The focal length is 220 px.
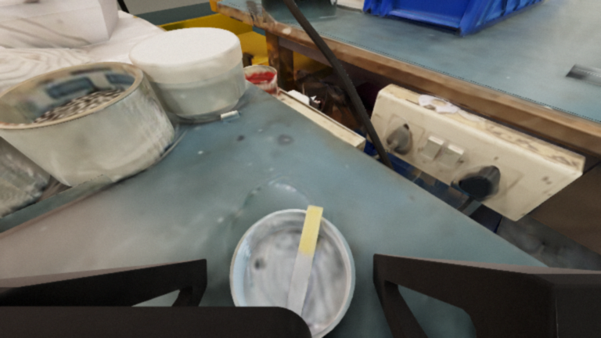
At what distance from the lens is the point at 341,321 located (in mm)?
101

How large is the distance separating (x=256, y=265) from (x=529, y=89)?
1.093ft

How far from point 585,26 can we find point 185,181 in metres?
0.677

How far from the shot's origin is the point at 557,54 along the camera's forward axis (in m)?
0.307

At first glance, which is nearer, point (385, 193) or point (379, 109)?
point (385, 193)

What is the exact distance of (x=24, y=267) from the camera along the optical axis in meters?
0.119

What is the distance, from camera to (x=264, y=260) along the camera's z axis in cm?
11.3

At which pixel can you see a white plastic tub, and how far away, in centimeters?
(215, 104), 19.2 centimeters

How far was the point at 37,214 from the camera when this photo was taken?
0.450 ft

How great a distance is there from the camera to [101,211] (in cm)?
14.2

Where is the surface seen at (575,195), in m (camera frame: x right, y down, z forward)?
(0.311, 0.031, 0.249)

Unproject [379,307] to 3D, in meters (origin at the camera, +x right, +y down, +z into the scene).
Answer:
(0.037, 0.066, 0.104)

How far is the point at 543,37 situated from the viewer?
0.352m

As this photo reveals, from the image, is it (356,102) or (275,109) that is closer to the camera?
(356,102)

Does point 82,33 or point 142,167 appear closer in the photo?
point 142,167

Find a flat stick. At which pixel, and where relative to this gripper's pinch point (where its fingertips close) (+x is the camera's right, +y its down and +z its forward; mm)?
(309, 224), offset (10, -23, -1)

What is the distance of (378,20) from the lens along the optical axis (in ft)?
1.402

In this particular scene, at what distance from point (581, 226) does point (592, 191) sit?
0.169 ft

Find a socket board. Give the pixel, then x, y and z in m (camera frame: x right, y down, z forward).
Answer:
[498,152], at (0.217, -0.018, 0.241)

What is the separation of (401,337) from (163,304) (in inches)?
4.18
